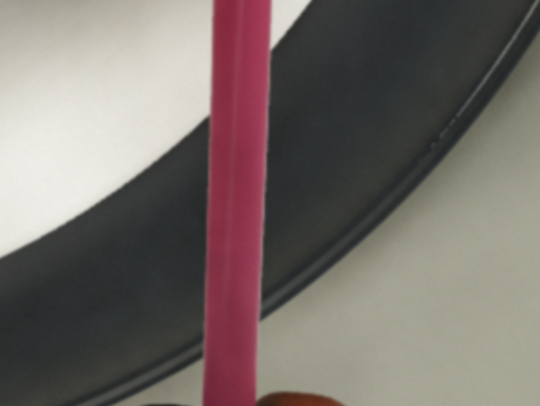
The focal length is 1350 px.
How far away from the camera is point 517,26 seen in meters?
0.174

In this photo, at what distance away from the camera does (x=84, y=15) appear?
156 mm

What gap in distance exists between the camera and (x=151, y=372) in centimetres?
18.7

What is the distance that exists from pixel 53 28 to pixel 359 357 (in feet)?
0.220

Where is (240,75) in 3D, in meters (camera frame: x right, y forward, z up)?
(-0.002, 0.103, 0.010)

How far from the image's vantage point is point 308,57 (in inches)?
6.29

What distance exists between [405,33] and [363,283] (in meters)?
0.042

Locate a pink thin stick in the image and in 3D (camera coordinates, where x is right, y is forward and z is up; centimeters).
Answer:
(241, 183), at (-0.2, 10.7, 0.2)

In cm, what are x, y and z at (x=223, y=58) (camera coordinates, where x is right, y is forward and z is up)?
(-0.4, 10.3, 1.1)

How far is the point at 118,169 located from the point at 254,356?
0.177ft

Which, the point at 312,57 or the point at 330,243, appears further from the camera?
the point at 330,243

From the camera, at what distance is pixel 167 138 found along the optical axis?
162 mm

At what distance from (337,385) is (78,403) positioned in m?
0.036

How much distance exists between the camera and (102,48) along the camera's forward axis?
0.518 ft

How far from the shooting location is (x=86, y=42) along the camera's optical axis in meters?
0.157

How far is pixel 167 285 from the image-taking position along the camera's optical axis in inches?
6.73
